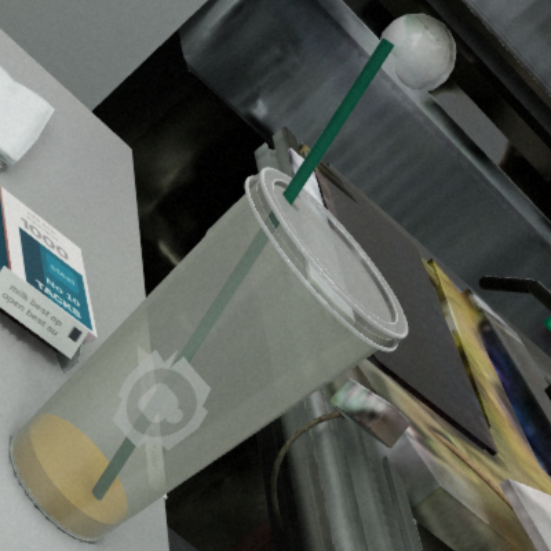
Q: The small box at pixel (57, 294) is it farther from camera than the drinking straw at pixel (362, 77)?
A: Yes
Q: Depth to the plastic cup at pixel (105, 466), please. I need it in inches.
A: ~26.3 inches
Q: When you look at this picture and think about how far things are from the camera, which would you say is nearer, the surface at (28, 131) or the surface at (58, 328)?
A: The surface at (58, 328)
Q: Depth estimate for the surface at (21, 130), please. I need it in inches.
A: ~38.2 inches
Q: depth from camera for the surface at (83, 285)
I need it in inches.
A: ~33.0 inches
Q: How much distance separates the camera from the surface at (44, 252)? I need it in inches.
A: ~32.5 inches
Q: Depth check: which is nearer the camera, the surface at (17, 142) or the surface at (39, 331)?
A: The surface at (39, 331)
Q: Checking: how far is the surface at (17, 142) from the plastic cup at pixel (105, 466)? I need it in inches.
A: ~13.3 inches
